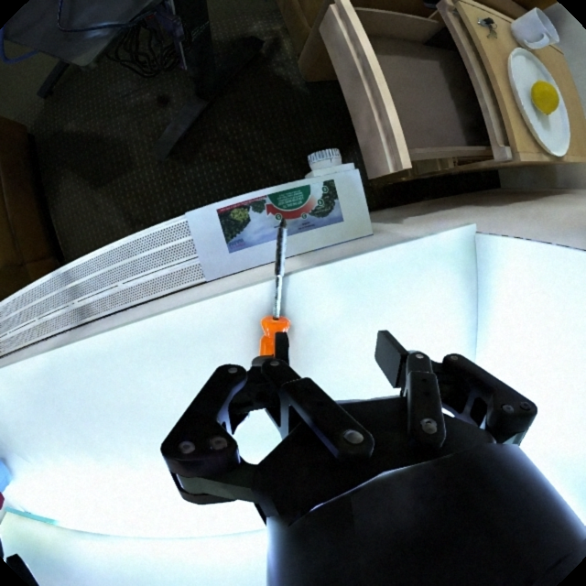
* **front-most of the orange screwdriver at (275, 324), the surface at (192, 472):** the surface at (192, 472)
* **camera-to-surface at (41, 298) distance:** 15.0 inches
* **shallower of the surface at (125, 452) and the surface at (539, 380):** the surface at (539, 380)
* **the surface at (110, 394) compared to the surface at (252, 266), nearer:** the surface at (110, 394)
